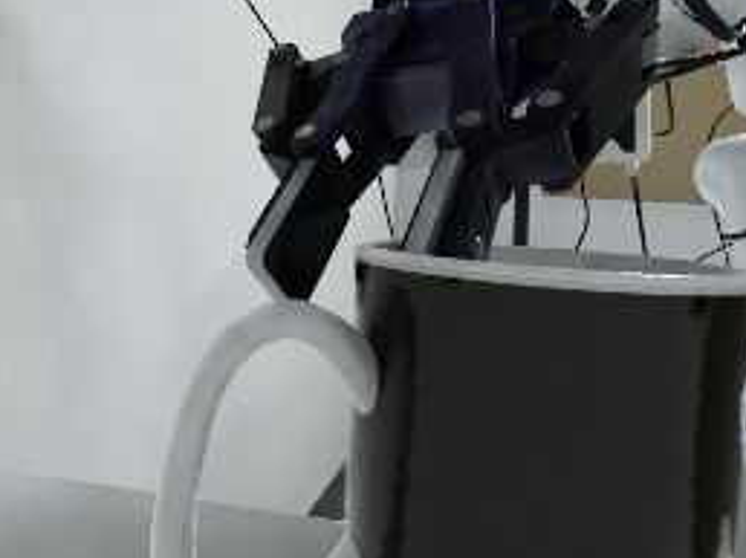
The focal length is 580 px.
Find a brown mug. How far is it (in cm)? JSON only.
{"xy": [628, 380], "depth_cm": 9.3}
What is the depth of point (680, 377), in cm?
9.5
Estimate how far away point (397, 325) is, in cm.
10.8
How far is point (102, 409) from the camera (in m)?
0.92
